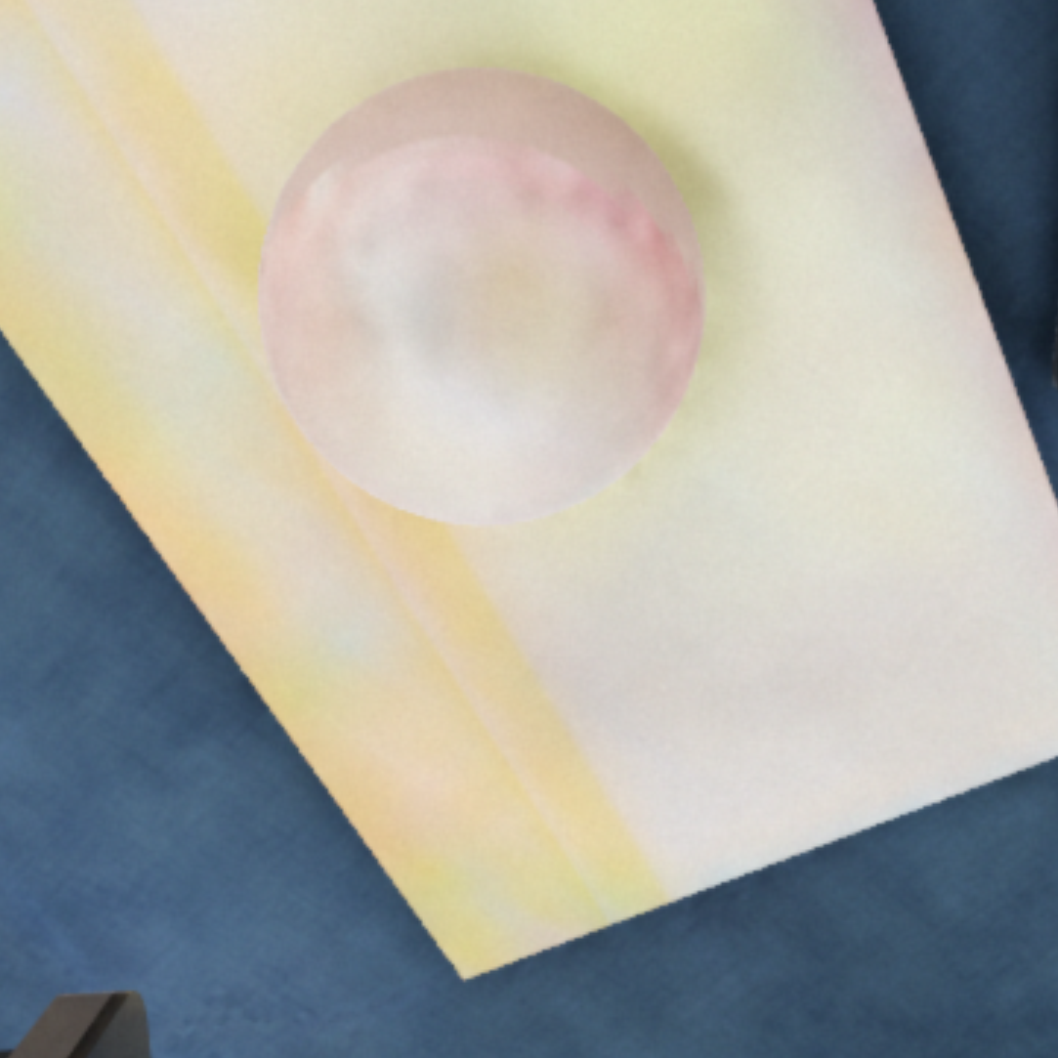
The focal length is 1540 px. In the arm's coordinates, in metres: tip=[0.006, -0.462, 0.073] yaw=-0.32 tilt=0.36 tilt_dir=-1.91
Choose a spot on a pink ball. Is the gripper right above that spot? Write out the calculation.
Pink ball: pixel (517, 209)
Going straight down, the gripper lands at: (576, 459)
Error right in the image ~ -0.007 m
Error up in the image ~ 0.059 m
Image right, in the arm's axes = (cos(yaw), sin(yaw)) = (cos(-0.32), sin(-0.32)) = (0.949, -0.315)
Image up, in the arm's axes = (-sin(yaw), cos(yaw)) = (0.315, 0.949)
Move = error right * image right + error up * image up = -0.007 * (0.949, -0.315) + 0.059 * (0.315, 0.949) = (0.012, 0.058) m
Target = tip + move = (0.006, -0.462) + (0.012, 0.058) = (0.018, -0.404) m
Distance to move = sqrt(0.012**2 + 0.058**2) = 0.059 m
Lined up (within 0.02 m)? 0.059 >= 0.02, so no
